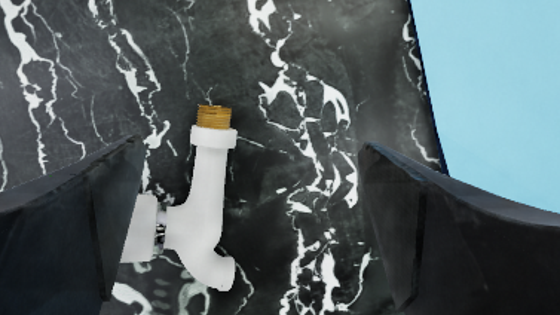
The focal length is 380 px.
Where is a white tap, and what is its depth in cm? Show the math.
Location: (201, 219)
Edge pixels: (179, 258), (218, 105)
Apparent span = √((218 − 179)² + (258 − 105)²) = 158 px
Actual span ≈ 9.3 cm
Depth = focal length × actual span / apparent span = 380 × 9.3 / 158 = 22.4 cm
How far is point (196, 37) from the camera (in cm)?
23.3
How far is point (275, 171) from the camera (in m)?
0.24
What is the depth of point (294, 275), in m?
0.24
